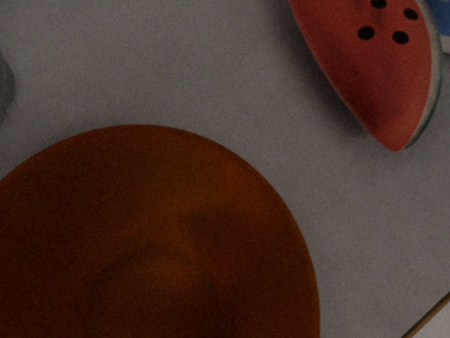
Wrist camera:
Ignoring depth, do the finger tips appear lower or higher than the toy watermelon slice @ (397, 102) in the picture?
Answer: The finger tips are lower in the picture.
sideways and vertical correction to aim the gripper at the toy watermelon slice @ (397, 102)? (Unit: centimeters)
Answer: Roughly 9.3 cm to the right and 5.1 cm up.
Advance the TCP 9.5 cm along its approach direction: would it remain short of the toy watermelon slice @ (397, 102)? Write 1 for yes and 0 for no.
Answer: 0
